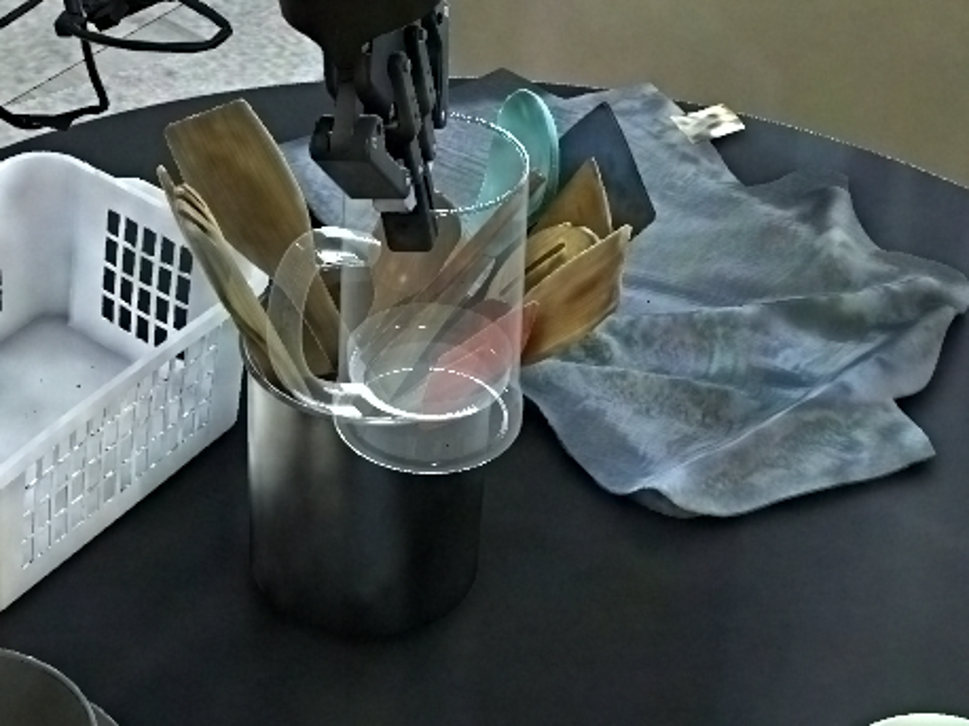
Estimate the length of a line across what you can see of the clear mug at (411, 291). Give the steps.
Real size ≈ 12.3 cm
Edges: (270, 288), (522, 295)
Size in pixels = √((522 - 270)² + (295 - 288)²) = 252 px
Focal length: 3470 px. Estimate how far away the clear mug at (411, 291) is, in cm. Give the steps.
Depth = focal length · real size / size in pixels = 3470 · 12.3 / 252 = 169.4 cm
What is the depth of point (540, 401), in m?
2.052
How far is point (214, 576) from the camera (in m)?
1.938
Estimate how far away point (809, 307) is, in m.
2.117
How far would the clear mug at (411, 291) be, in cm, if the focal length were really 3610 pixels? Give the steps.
Depth = focal length · real size / size in pixels = 3610 · 12.3 / 252 = 176.2 cm
